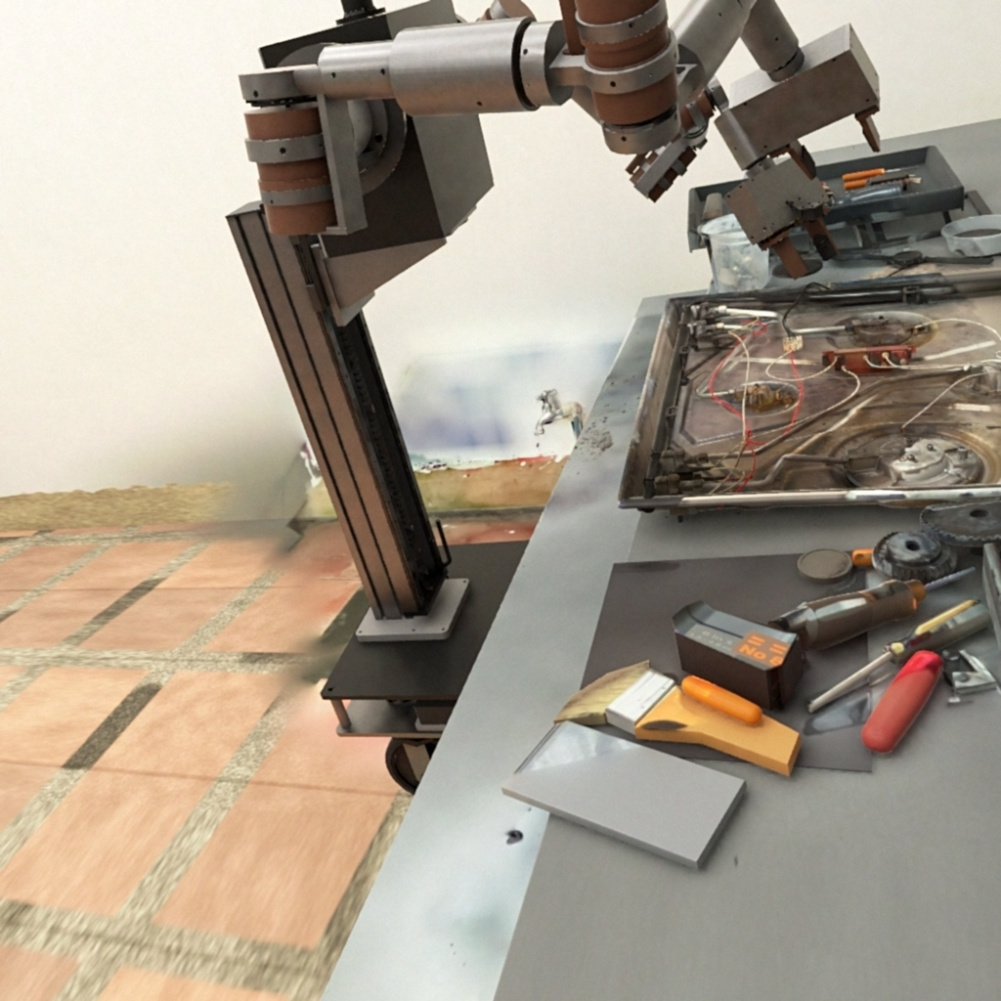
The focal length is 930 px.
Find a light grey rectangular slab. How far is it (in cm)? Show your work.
Location: (667, 795)
Opposite edges: (531, 751), (724, 826)
Apparent size = √((724 − 531)² + (826 − 751)²) = 207 px
Physical size ≈ 15.7 cm
Distance from the camera = focal length × physical size ÷ apparent size = 930 × 15.7 ÷ 207 = 70.5 cm
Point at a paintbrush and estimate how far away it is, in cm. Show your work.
Location: (642, 714)
Opposite edges: (584, 688), (800, 736)
Apparent size = √((800 − 584)² + (736 − 688)²) = 221 px
Physical size ≈ 17.5 cm
Distance from the camera = focal length × physical size ÷ apparent size = 930 × 17.5 ÷ 221 = 73.6 cm
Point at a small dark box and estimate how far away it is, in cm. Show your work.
Location: (764, 658)
Opposite edges: (674, 633), (800, 678)
Apparent size = √((800 − 674)² + (678 − 633)²) = 134 px
Physical size ≈ 10.1 cm
Distance from the camera = focal length × physical size ÷ apparent size = 930 × 10.1 ÷ 134 = 70.1 cm
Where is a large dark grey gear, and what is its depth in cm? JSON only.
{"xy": [953, 525], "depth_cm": 79.9}
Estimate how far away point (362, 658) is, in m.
1.74
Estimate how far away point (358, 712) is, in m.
1.75
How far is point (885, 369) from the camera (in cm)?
111.2
